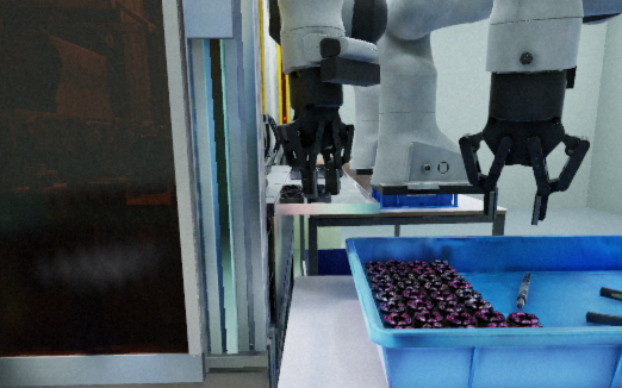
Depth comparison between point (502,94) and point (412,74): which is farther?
point (412,74)
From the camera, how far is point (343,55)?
roughly 21.6in
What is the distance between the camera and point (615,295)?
roughly 23.1in
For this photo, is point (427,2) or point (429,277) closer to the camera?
point (429,277)
